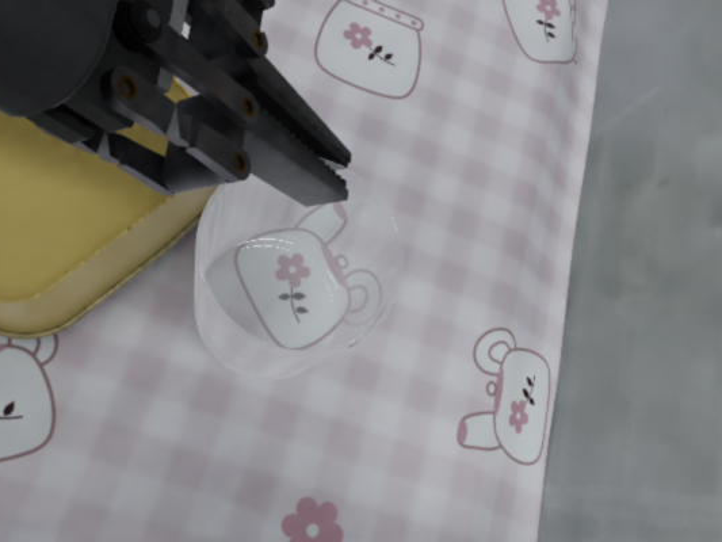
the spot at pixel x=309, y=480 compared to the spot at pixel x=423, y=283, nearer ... The spot at pixel x=309, y=480
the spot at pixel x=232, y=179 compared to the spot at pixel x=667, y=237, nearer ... The spot at pixel x=232, y=179
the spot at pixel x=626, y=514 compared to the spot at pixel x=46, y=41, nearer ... The spot at pixel x=46, y=41
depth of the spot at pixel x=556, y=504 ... 49 in
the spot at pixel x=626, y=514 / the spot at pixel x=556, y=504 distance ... 6 in
